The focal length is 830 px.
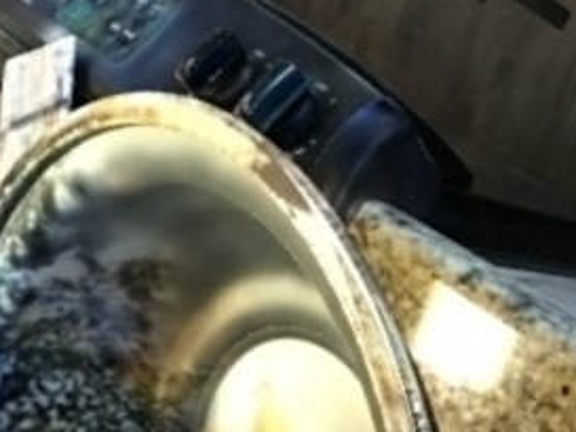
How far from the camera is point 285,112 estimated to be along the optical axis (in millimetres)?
546

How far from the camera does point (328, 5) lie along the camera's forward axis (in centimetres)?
182.8

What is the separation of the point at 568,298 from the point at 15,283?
461 mm

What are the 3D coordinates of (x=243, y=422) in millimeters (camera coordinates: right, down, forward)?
(-16, 76, 304)

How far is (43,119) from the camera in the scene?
72.3cm

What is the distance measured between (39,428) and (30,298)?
0.181 ft

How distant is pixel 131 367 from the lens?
0.333m

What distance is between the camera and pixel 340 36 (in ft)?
5.863

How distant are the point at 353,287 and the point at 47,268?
163mm

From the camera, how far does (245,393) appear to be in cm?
30.5

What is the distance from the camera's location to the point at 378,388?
0.541 feet

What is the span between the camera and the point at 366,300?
17.0 cm

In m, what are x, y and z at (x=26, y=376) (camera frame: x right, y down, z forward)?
(-0.096, 0.061, 0.325)
